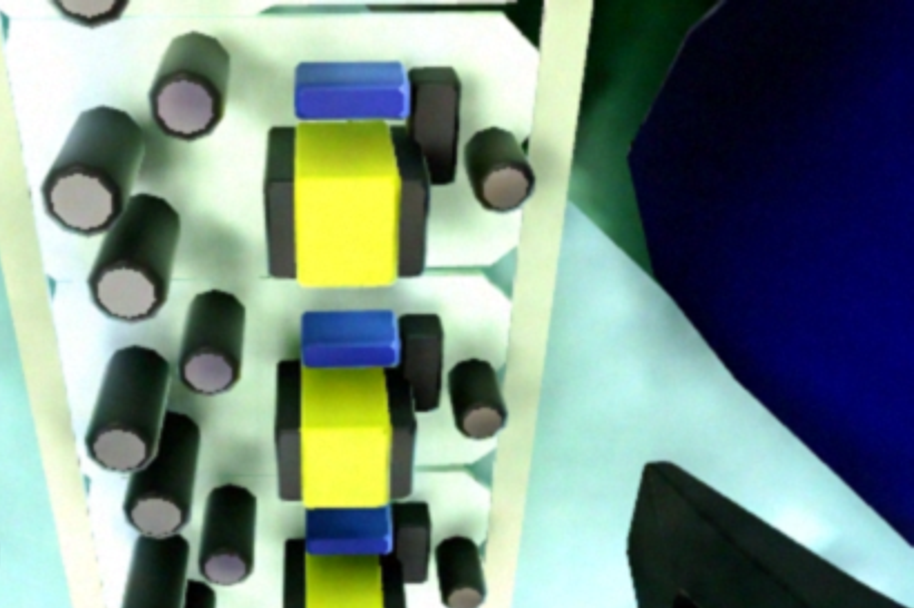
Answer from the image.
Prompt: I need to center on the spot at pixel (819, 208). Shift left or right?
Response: right

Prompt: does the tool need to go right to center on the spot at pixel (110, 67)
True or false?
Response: false

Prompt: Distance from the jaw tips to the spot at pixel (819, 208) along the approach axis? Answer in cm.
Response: 1.2 centimetres

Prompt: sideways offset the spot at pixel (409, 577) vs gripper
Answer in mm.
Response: right: 13 millimetres

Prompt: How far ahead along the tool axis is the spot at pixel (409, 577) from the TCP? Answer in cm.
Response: 1.0 centimetres

